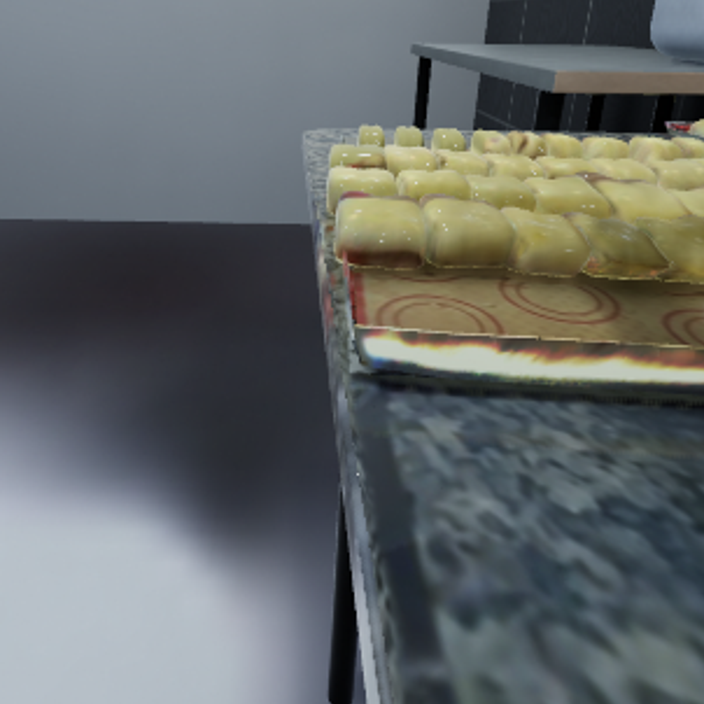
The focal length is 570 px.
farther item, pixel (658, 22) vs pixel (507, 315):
Pixel (658, 22)
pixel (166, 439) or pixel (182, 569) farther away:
Pixel (166, 439)
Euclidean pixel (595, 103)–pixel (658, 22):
66.0 centimetres
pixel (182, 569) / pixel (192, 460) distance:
25.2 centimetres
